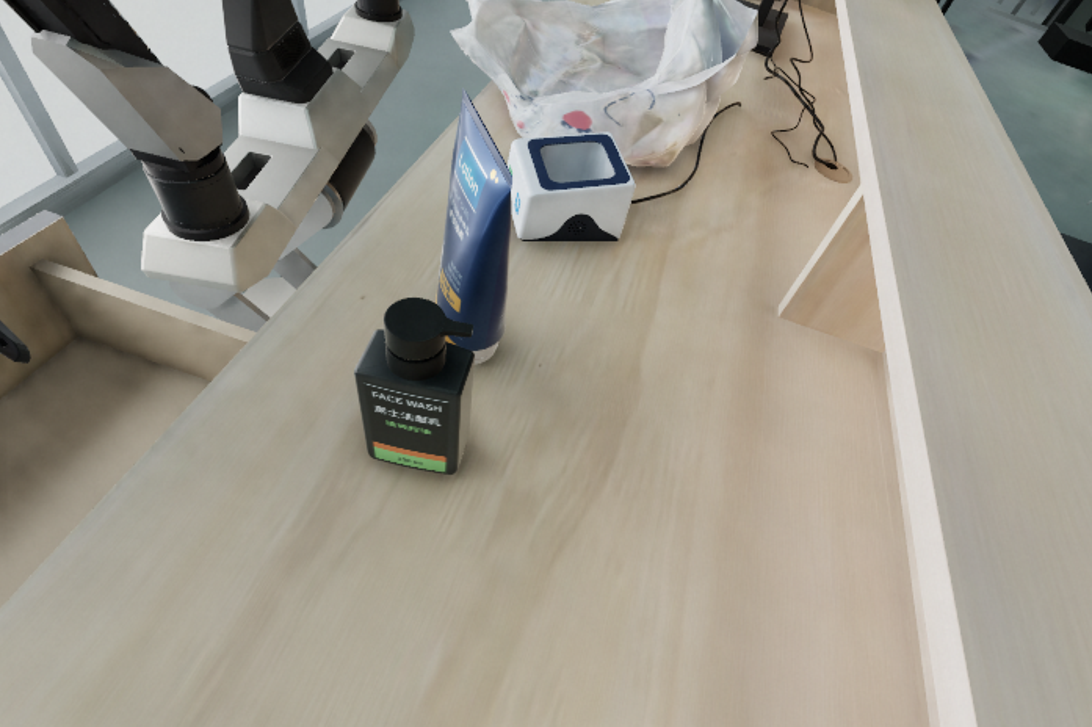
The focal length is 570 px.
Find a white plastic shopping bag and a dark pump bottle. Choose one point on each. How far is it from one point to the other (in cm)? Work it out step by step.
White plastic shopping bag: at (561, 71), depth ~ 81.5 cm
Dark pump bottle: at (401, 386), depth ~ 31.8 cm
Difference across the image ~ 42.5 cm
Depth difference = 81.5 - 31.8 = 49.7 cm
Straight-line distance = sqrt(difference across the image**2 + depth difference**2) = sqrt(42.5**2 + 49.7**2) = 65.4 cm
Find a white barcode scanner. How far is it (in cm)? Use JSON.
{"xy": [547, 182], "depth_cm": 54.1}
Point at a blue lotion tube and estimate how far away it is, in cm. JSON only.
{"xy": [483, 285], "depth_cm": 37.5}
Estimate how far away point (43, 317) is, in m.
0.503
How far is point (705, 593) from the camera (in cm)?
38.5
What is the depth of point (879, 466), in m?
0.489
